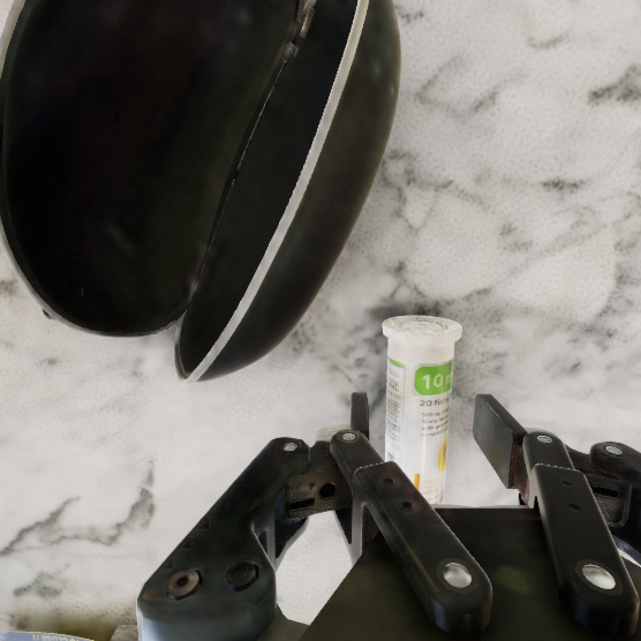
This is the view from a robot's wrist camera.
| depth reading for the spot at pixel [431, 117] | 152 mm |
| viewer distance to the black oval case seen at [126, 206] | 163 mm |
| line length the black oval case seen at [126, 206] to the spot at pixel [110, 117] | 35 mm |
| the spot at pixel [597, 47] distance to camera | 140 mm |
